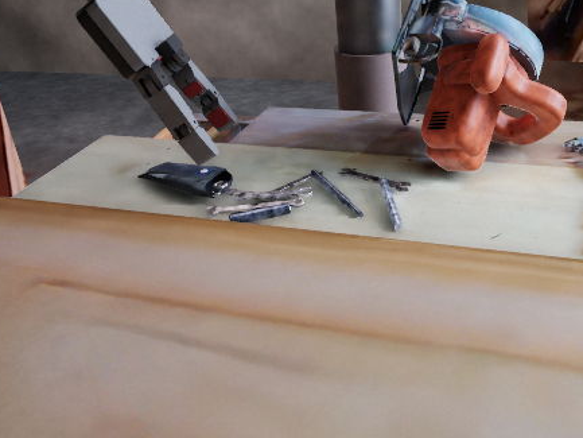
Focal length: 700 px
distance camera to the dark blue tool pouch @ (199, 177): 1120 mm
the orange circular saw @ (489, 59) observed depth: 955 mm
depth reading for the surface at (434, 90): 1066 mm
